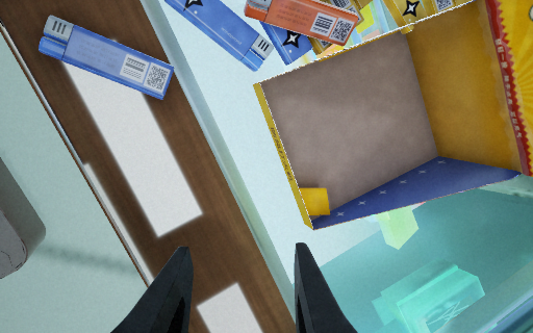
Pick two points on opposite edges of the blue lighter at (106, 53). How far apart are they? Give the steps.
Actual size ≈ 2.5 cm
Edge pixels: (98, 75), (112, 40)
Apparent size = √((112 − 98)² + (75 − 40)²) = 38 px
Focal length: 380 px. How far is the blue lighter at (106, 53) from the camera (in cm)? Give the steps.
Distance from the camera = focal length × actual size ÷ apparent size = 380 × 2.5 ÷ 38 = 25.0 cm
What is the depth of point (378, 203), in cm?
31.3
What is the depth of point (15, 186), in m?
1.007
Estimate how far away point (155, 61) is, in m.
0.262
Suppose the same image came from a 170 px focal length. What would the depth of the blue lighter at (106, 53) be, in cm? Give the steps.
Distance from the camera = focal length × actual size ÷ apparent size = 170 × 2.5 ÷ 38 = 11.2 cm
